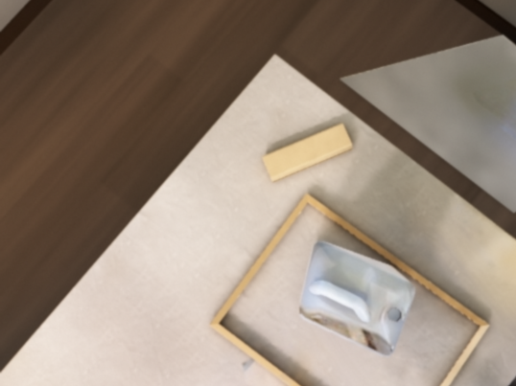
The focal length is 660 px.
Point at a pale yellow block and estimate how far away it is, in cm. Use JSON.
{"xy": [294, 154], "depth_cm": 130.5}
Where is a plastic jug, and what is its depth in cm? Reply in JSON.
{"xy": [371, 300], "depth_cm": 107.0}
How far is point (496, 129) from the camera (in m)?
1.924
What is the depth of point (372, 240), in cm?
127.7
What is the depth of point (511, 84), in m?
1.744
